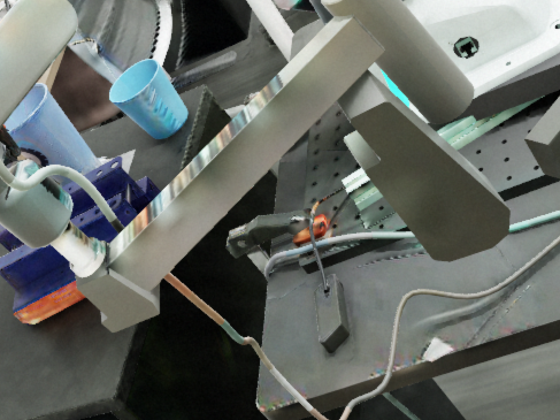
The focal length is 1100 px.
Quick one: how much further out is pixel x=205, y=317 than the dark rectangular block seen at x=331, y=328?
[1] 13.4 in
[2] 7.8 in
[1]
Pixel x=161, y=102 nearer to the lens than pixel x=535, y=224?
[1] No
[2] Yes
[1]
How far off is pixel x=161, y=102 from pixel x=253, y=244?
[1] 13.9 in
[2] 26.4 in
[1]
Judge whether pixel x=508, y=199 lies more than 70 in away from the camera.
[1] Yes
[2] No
[2]
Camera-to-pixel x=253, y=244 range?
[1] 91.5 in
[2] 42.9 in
[2]
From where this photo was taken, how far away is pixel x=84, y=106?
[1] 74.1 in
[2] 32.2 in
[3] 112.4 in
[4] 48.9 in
[3]
